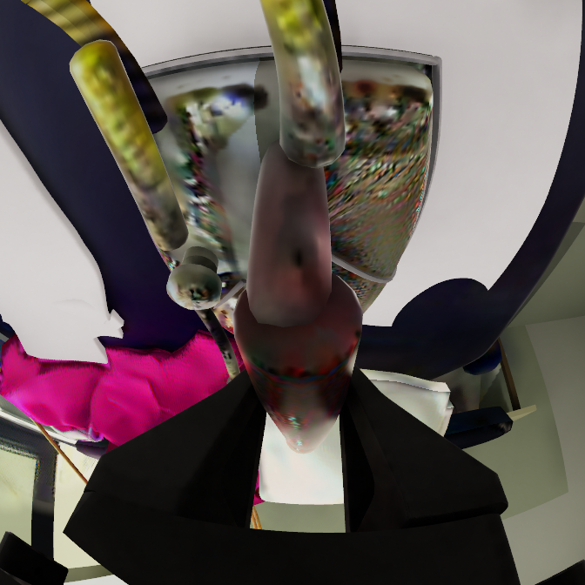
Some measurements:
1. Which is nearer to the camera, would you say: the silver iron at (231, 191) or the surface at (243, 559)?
the surface at (243, 559)
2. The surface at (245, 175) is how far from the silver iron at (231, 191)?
7 mm
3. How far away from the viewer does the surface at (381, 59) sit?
94 mm
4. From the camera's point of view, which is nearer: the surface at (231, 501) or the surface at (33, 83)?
the surface at (231, 501)
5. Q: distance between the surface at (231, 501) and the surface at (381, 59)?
165 mm
